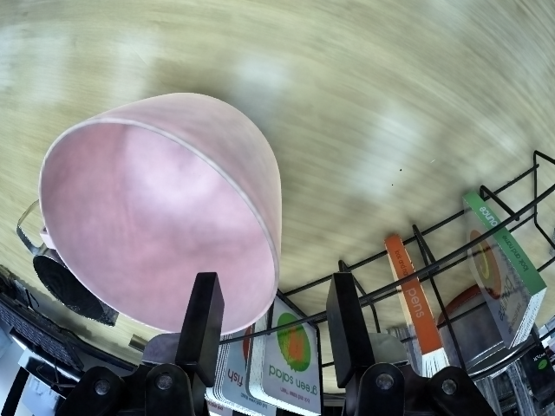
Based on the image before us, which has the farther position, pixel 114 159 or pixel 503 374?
pixel 503 374

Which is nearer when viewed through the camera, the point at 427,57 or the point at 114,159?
the point at 427,57

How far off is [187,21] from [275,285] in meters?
0.15

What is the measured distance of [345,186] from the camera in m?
0.17

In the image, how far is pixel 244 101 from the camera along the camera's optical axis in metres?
0.15

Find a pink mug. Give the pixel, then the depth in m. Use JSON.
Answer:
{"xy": [186, 165], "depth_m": 0.168}

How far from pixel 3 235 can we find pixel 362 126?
50.8 cm

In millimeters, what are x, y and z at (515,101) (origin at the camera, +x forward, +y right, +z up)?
(123, 175, 78)

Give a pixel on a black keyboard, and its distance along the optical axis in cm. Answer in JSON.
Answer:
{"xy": [11, 316], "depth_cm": 27.3}

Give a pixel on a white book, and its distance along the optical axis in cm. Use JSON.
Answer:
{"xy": [284, 351], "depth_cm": 19.7}

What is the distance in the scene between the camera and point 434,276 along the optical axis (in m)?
0.21

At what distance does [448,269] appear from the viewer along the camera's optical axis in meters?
0.21

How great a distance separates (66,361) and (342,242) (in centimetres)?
54.4

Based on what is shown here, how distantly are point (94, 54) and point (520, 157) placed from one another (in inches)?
13.12

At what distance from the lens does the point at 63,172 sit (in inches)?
3.93

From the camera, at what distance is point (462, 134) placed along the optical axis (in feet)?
0.47

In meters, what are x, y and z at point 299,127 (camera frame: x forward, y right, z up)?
(0.154, 0.014, 0.049)

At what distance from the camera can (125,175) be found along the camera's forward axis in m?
0.17

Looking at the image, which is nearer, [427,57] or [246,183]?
[246,183]

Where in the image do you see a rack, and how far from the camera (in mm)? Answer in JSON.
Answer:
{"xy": [419, 236], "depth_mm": 169}

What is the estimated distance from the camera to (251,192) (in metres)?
0.08
